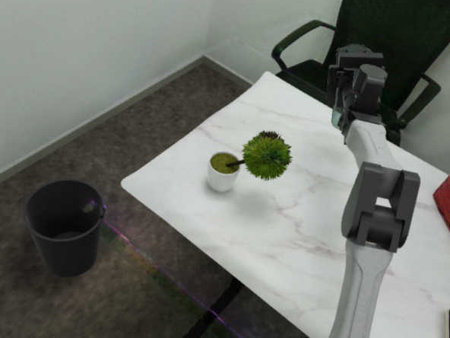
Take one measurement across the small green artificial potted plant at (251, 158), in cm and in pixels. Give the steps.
Real span: about 19.5 cm
Edge pixels: (207, 169), (290, 150)
Span in pixels = sqrt((290 - 207)^2 + (169 - 150)^2) = 85 px
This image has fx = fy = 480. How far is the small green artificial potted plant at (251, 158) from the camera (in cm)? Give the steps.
Depth = focal length * real span / span in pixels = 480 * 19.5 / 85 = 110.1 cm
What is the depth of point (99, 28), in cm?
193.6
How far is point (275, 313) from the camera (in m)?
1.757
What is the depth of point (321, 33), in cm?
219.7
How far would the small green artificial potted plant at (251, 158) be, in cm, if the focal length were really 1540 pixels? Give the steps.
Depth = focal length * real span / span in pixels = 1540 * 19.5 / 85 = 353.3 cm
